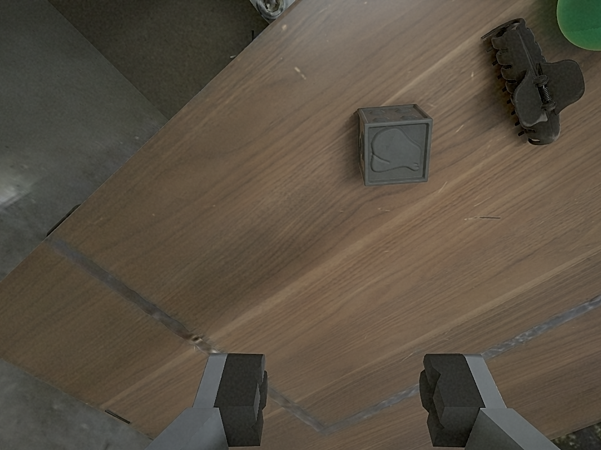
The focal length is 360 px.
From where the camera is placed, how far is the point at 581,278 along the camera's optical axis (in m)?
0.410

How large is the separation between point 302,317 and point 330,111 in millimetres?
256

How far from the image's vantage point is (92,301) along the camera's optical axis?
453 mm

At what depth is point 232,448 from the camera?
0.613 metres

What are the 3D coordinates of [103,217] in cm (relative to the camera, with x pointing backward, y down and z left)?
(-39.2, -0.8, 20.6)

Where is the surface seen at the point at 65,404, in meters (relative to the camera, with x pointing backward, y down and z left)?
(-0.542, 0.259, 0.337)

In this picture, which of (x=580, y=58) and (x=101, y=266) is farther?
(x=101, y=266)

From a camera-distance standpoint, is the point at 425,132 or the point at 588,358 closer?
the point at 425,132

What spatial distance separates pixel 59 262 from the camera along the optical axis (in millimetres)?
425

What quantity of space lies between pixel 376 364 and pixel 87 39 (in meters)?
1.189

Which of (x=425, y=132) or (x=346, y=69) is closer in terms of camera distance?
(x=425, y=132)

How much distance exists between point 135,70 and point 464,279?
3.693ft

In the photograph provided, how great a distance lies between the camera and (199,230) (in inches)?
15.57

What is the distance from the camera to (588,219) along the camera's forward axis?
1.216 feet

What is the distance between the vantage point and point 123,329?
1.562 ft

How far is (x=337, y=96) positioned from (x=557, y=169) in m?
0.231

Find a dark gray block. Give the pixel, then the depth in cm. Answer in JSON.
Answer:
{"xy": [386, 153], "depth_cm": 28.8}

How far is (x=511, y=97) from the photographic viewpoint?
0.291 metres
